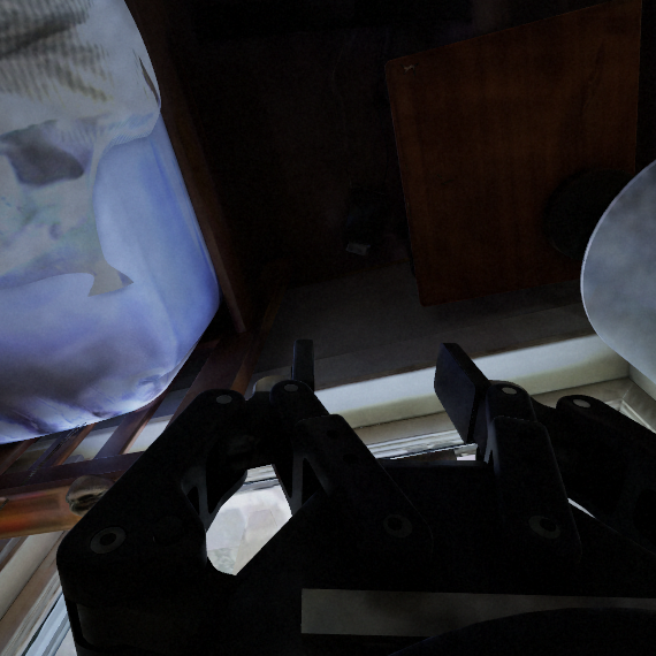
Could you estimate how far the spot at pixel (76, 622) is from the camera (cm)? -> 7.6 cm
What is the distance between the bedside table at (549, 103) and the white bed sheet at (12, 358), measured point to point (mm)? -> 854 mm
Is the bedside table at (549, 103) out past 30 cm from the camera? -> yes
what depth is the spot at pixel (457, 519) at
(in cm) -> 8.5 cm
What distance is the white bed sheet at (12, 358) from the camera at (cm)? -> 55.3 cm
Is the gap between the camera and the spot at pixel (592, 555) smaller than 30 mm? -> no
